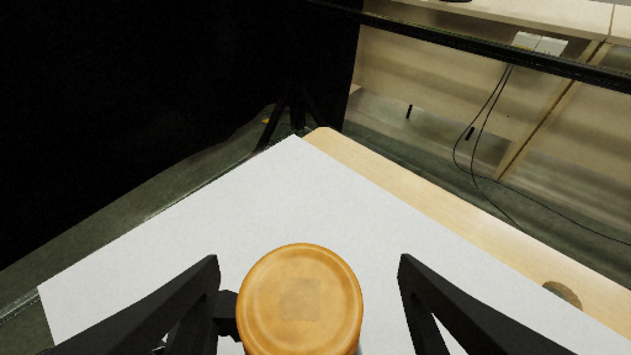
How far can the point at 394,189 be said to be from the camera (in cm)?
52.3

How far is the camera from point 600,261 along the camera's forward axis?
1.11 metres

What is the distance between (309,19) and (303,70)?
0.884ft

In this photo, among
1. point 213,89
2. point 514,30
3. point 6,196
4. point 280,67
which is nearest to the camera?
point 6,196

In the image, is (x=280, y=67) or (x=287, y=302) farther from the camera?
(x=280, y=67)

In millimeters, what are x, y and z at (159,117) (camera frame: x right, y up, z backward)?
(-756, 290, -1251)

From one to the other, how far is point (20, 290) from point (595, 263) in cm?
234.5

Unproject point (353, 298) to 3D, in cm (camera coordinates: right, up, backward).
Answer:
(1.2, -3.8, -8.0)

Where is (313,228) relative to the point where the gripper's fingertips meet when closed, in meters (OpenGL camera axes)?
(-0.001, -0.049, -0.322)

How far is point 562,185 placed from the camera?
1427 millimetres

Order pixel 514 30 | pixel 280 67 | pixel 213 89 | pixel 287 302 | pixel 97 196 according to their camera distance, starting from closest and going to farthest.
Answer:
pixel 287 302, pixel 514 30, pixel 97 196, pixel 213 89, pixel 280 67

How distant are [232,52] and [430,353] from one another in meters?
1.55

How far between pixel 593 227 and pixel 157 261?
1790mm

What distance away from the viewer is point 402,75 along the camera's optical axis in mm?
1487

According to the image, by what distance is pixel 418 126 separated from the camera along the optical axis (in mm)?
1800

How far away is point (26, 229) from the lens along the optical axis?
1026 mm

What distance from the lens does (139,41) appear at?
1.01 meters

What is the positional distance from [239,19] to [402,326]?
4.967 ft

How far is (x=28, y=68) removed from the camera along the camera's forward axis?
0.82 metres

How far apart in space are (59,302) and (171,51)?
1.09 metres

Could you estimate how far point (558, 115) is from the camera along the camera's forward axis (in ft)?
3.69

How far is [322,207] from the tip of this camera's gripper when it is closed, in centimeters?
35.3

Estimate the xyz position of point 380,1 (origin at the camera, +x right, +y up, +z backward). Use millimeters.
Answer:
(339, 919, -1350)

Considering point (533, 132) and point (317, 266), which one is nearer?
point (317, 266)

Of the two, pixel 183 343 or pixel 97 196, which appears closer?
pixel 183 343

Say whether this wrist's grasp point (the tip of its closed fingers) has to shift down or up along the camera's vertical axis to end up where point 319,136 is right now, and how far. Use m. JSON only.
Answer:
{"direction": "up", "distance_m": 0.139}

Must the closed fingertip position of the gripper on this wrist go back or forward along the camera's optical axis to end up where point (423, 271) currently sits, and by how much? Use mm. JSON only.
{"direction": "back", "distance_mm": 21}
